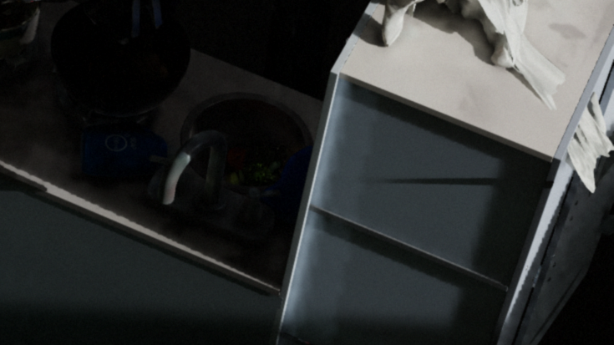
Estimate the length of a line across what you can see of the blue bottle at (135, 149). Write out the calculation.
Actual size ≈ 10.5 cm
Edges: (80, 149), (167, 149)
Apparent size = 167 − 80 = 87 px
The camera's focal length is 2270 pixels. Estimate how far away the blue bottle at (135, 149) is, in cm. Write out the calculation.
Distance = focal length × actual size / apparent size = 2270 × 10.5 / 87 = 274.0 cm
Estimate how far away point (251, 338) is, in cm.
273.1
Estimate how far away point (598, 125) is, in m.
2.377
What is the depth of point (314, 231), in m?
2.563
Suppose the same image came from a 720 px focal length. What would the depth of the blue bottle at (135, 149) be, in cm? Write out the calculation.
Distance = focal length × actual size / apparent size = 720 × 10.5 / 87 = 86.9 cm
